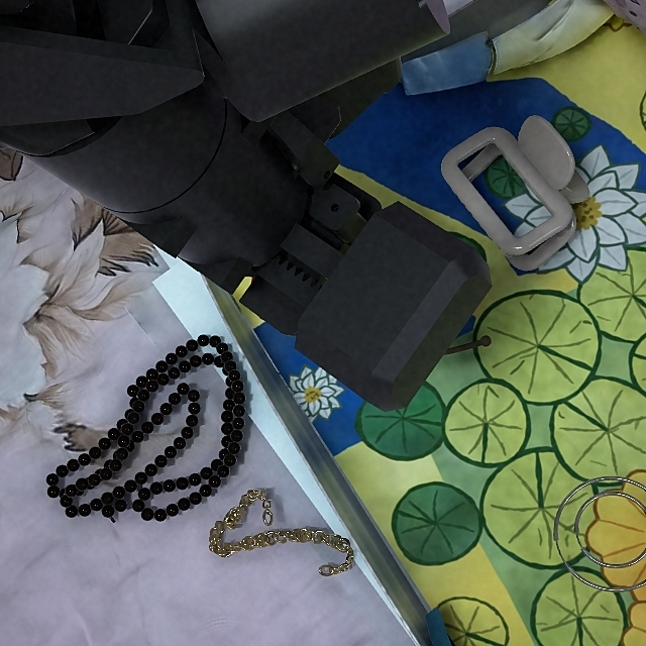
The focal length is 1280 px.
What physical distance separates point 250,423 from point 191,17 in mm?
300

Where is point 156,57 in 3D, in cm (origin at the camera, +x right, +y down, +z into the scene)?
(-4.1, -6.6, 31.7)

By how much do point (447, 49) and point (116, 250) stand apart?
19.2 cm

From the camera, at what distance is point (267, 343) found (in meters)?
0.61

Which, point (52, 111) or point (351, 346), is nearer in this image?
point (52, 111)

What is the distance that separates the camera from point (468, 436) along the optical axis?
1.880 feet

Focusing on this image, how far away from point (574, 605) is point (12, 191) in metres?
0.35

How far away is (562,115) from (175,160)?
0.30 meters

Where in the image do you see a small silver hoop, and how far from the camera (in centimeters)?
[636, 560], 53.6 centimeters

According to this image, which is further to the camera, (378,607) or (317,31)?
(378,607)

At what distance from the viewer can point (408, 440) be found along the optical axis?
577 millimetres

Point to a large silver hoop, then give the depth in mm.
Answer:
(560, 510), 550 mm

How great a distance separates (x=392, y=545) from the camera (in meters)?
0.56

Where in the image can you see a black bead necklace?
[71,491]

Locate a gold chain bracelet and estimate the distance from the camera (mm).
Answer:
(214, 538), 578 mm

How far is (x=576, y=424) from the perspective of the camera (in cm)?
56.7

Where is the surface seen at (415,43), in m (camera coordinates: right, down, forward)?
(0.025, -0.076, 0.350)

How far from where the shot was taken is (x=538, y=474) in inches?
22.09

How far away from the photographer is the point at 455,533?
55.5 centimetres

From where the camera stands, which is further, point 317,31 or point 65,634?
point 65,634

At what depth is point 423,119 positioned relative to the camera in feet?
2.08
